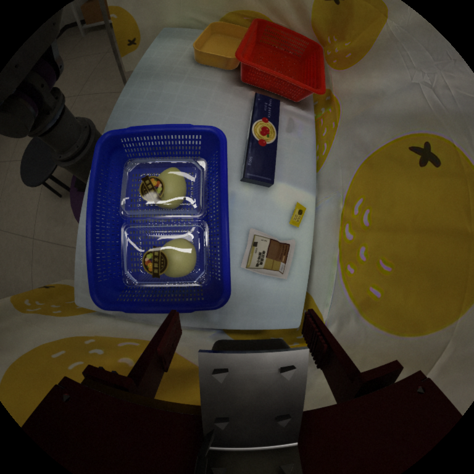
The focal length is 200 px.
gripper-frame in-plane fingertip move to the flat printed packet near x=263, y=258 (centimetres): right: 5.7; down: 4.3
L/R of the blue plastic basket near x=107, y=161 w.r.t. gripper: left
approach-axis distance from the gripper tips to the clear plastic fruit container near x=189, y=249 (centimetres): 22.4
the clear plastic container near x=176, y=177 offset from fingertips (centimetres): left: 11.9; up: 13.5; forward: 24.8
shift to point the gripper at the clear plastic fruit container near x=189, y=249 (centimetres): left: 9.2; up: 0.1
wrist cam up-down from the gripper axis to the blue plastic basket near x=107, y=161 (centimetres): up: 18.0
